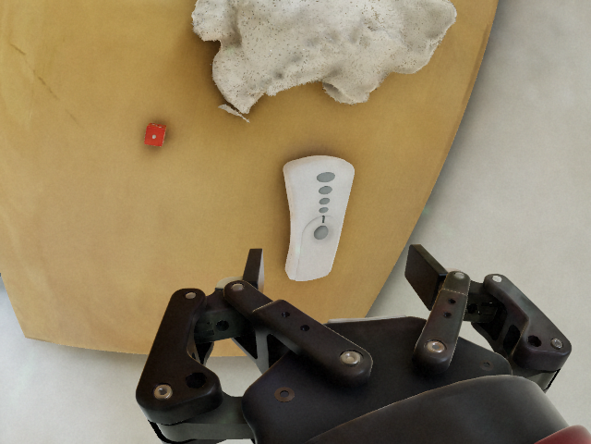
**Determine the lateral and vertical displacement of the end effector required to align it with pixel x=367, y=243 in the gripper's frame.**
6.8 centimetres right, 5.9 centimetres down

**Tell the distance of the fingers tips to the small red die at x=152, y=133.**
15.5 centimetres

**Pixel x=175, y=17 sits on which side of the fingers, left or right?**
left

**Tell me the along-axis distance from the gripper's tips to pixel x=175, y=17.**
5.2 centimetres

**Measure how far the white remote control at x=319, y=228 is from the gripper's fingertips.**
8.8 centimetres

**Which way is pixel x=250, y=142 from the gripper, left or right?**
left

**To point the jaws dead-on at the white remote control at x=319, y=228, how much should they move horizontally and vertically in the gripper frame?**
0.2 centimetres right, 1.5 centimetres down

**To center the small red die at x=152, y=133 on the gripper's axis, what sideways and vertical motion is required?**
12.6 centimetres left, 7.4 centimetres up

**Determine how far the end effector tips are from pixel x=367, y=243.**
17.8 centimetres

